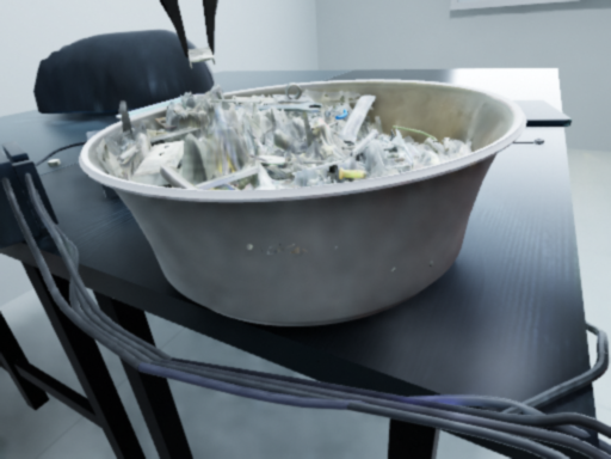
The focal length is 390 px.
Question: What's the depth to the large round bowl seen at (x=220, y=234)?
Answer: 17.8 centimeters, roughly.

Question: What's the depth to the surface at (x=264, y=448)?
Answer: 92.2 centimeters, roughly.

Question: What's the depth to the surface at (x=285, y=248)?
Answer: 17.8 centimeters, roughly.

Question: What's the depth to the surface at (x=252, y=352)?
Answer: 24.4 centimeters, roughly.

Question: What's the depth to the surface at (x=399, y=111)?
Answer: 35.4 centimeters, roughly.

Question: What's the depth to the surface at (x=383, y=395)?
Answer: 17.6 centimeters, roughly.

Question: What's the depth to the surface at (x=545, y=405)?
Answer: 17.3 centimeters, roughly.

